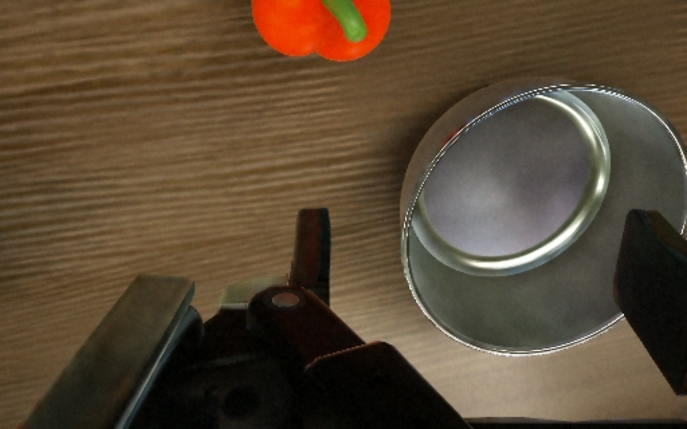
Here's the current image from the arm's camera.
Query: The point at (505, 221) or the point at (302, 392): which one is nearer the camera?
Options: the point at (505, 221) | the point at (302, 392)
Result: the point at (302, 392)
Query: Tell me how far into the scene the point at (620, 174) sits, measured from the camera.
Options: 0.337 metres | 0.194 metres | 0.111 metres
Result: 0.337 metres
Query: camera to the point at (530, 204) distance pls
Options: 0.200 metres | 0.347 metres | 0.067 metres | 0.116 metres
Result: 0.347 metres
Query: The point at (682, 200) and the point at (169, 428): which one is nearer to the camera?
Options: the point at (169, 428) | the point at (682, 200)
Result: the point at (169, 428)
